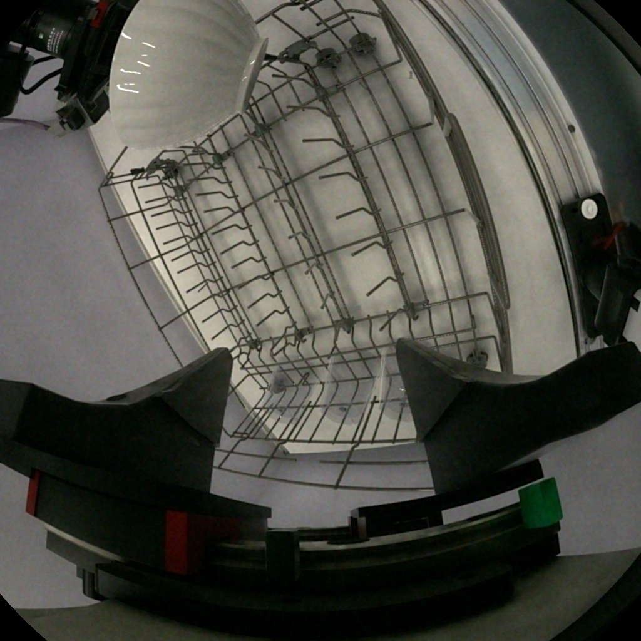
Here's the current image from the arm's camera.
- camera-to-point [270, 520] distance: 576 mm
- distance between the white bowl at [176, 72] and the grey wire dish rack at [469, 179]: 202 mm
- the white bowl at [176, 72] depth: 86 mm
